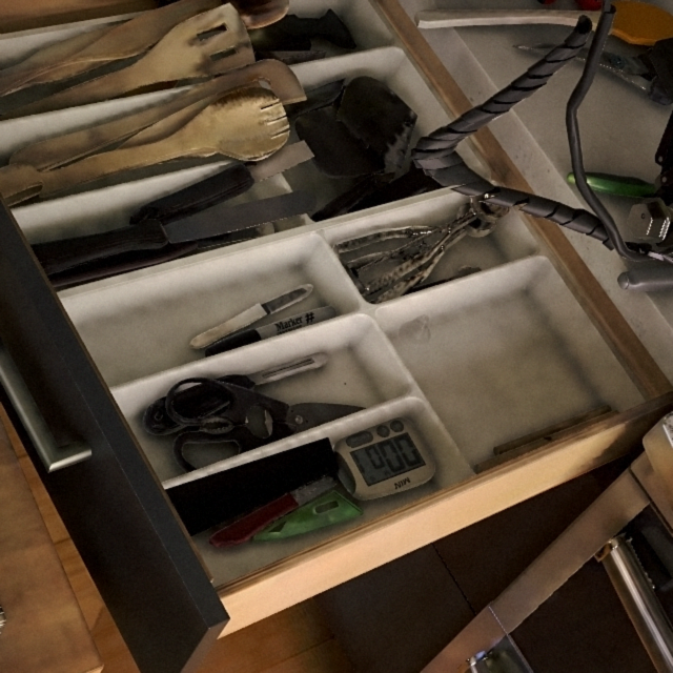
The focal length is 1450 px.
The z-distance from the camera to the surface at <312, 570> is 3.7 feet.
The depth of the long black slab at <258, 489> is 3.9 feet.
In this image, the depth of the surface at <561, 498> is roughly 4.8 feet.
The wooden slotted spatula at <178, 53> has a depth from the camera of 4.5 feet.
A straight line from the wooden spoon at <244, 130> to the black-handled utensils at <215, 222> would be 0.3 feet long.
